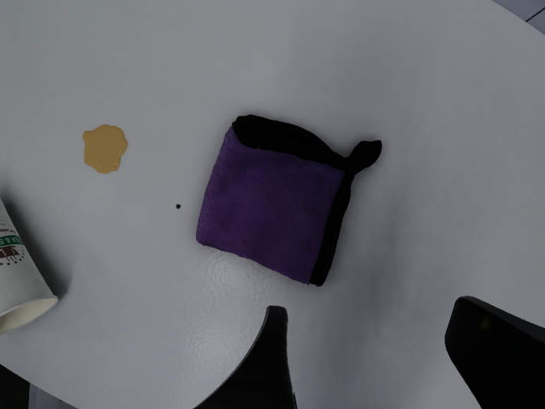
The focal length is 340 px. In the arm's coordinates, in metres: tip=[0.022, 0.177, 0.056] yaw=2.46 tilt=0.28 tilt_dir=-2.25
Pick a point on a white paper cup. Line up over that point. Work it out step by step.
White paper cup: at (6, 296)
Going straight down, the gripper lands at: (310, 260)
Offset right in the picture ≈ -0.235 m
Offset up in the picture ≈ -0.030 m
Picture right, in the arm's axes = (cos(yaw), sin(yaw)) = (cos(2.46), sin(2.46)) = (-0.777, 0.630)
Picture up, in the arm's axes = (-sin(yaw), cos(yaw)) = (-0.630, -0.777)
Move = offset right × picture right + offset up × picture up = -0.235 × (-0.777, 0.630) + (-0.030) × (-0.630, -0.777) = (0.201, -0.125) m
Goal = tip + move = (0.022, 0.177) + (0.201, -0.125) = (0.223, 0.052) m
Length of the move = √(0.201² + (-0.125)²) = 0.237 m
Already lined up (within 0.02 m)? 0.237 ≥ 0.02, so no
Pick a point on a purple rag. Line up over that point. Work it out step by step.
Purple rag: at (277, 194)
Going straight down, the gripper lands at: (310, 260)
Offset right in the picture ≈ -0.027 m
Offset up in the picture ≈ 0.052 m
Picture right, in the arm's axes = (cos(yaw), sin(yaw)) = (cos(2.46), sin(2.46)) = (-0.777, 0.630)
Picture up, in the arm's axes = (-sin(yaw), cos(yaw)) = (-0.630, -0.777)
Move = offset right × picture right + offset up × picture up = -0.027 × (-0.777, 0.630) + 0.052 × (-0.630, -0.777) = (-0.012, -0.057) m
Goal = tip + move = (0.022, 0.177) + (-0.012, -0.057) = (0.010, 0.120) m
Length of the move = √((-0.012)² + (-0.057)²) = 0.058 m
Already lined up (within 0.02 m)? 0.058 ≥ 0.02, so no
